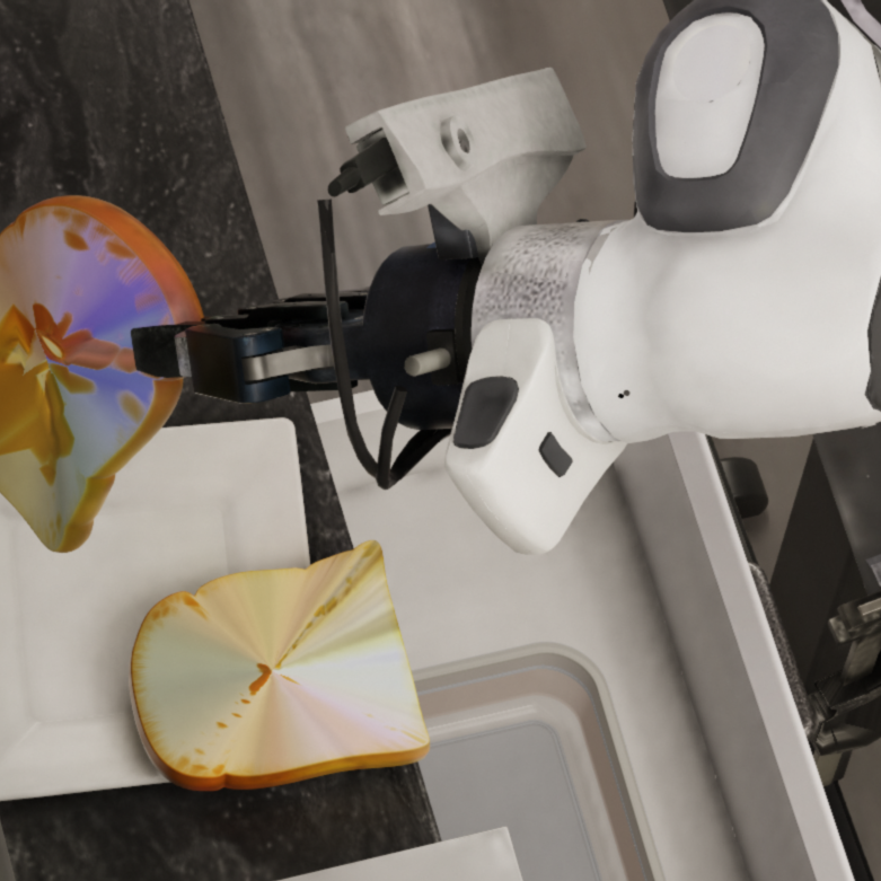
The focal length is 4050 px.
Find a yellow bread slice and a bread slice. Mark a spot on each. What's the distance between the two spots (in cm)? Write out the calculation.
Yellow bread slice: at (289, 667), depth ~ 191.8 cm
Bread slice: at (36, 290), depth ~ 170.5 cm
Difference across the image ~ 18.7 cm
Depth difference = 191.8 - 170.5 = 21.3 cm
Straight-line distance = sqrt(difference across the image**2 + depth difference**2) = sqrt(18.7**2 + 21.3**2) = 28.3 cm
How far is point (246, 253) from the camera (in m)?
2.045
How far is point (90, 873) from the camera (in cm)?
191.0
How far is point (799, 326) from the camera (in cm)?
151.2
